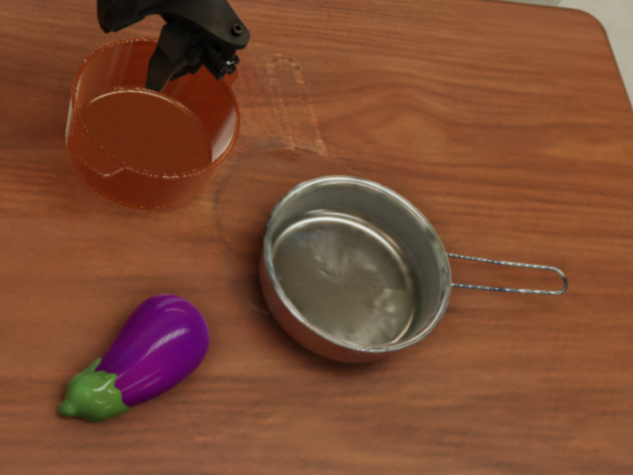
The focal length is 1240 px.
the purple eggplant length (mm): 72
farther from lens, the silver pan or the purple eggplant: silver pan
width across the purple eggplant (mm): 33
